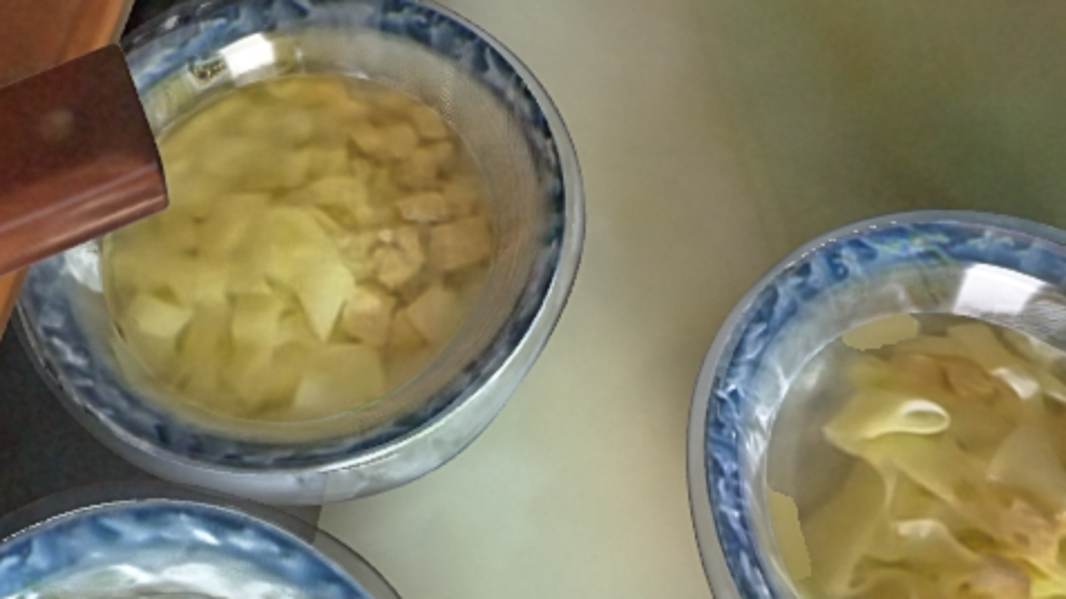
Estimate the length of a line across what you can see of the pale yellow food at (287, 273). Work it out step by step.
Actual span ≈ 15.3 cm
Endpoints: (212, 411), (389, 87)
Span in pixels = sqrt((389 - 212)^2 + (411 - 87)^2) = 369 px
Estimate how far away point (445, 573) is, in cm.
48.8
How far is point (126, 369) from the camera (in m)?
0.487
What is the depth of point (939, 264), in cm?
50.8
